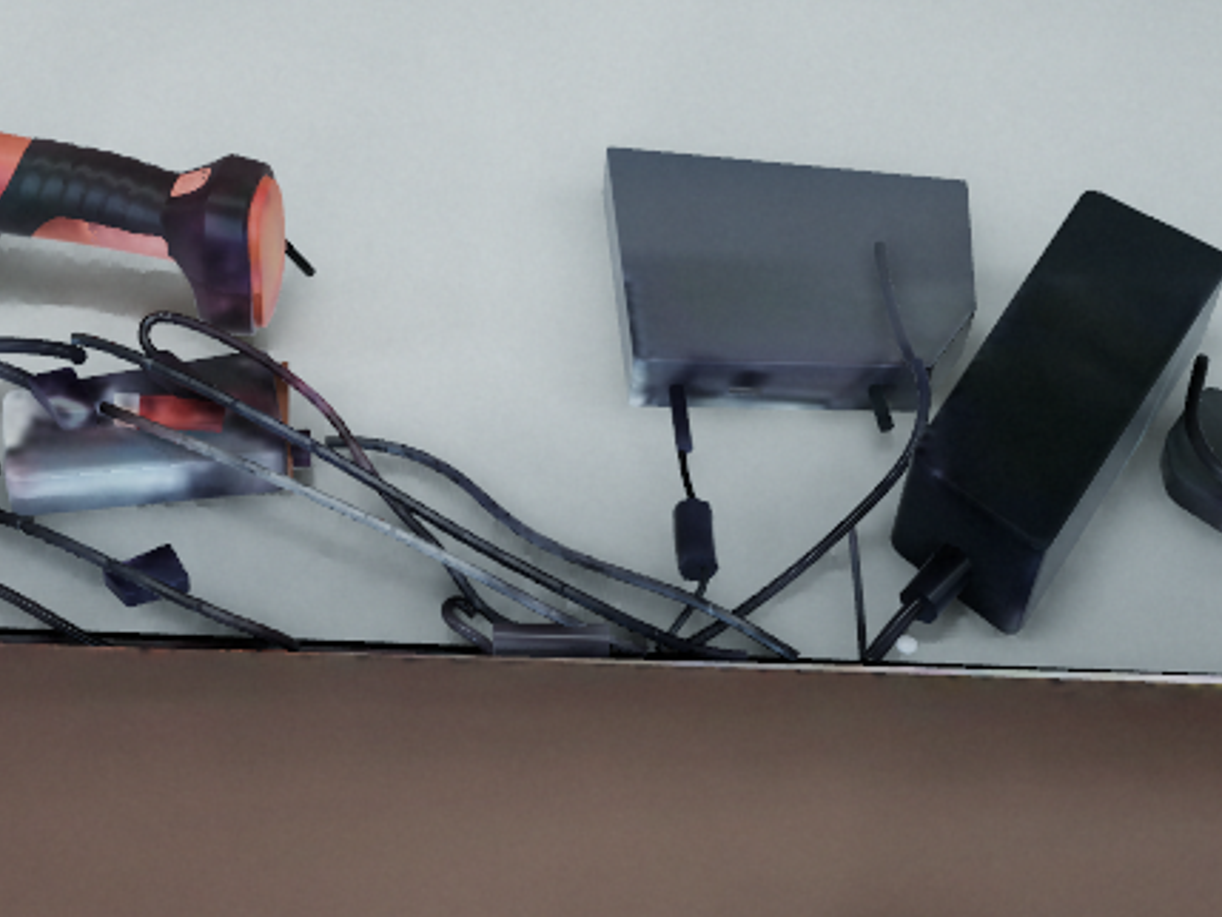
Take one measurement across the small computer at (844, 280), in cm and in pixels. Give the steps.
Real span ≈ 15.9 cm
Endpoints: (612, 275), (974, 284)
Span in the image = sqrt((974 - 612)^2 + (284 - 275)^2) = 362 px
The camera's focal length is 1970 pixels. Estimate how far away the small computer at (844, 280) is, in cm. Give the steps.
Depth = focal length * real span / span in the image = 1970 * 15.9 / 362 = 86.5 cm
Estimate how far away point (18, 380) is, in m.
0.781
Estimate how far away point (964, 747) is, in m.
0.699
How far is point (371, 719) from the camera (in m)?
0.691
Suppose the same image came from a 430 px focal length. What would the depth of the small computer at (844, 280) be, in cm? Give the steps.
Depth = focal length * real span / span in the image = 430 * 15.9 / 362 = 18.9 cm
